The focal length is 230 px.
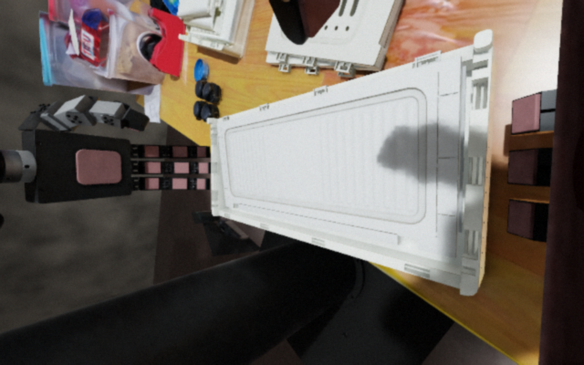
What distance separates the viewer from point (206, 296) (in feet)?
1.089

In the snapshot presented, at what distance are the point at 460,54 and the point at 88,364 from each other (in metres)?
0.457

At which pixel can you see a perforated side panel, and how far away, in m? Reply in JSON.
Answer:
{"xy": [272, 58], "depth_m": 0.407}

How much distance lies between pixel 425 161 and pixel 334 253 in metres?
0.353

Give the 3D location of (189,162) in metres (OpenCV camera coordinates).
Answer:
(-0.230, -0.044, 0.523)

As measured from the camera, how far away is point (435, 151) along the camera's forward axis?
22.5 centimetres

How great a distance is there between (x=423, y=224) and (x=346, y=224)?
0.094 m

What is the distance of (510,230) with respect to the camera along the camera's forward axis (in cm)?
17.1

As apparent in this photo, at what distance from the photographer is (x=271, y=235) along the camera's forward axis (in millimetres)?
793

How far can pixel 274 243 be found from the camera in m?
0.785

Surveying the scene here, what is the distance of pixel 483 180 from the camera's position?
0.622 feet

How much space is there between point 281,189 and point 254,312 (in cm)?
19.4

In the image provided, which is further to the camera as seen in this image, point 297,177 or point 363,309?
point 363,309

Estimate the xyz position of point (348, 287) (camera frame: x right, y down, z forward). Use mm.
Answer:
(129, 243, 537)

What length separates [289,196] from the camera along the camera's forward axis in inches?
15.09

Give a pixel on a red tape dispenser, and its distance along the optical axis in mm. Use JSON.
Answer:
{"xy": [171, 50], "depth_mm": 690}

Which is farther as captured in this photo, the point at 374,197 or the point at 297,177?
the point at 297,177

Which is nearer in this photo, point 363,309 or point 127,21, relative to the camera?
point 363,309

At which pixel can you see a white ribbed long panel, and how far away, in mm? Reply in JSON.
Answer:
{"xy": [380, 130], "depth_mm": 263}

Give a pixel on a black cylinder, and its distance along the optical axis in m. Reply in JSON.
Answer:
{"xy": [213, 96], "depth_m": 0.543}

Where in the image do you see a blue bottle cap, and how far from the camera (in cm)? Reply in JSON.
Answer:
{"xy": [199, 70], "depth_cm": 62.4}

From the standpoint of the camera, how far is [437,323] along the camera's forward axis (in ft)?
1.478
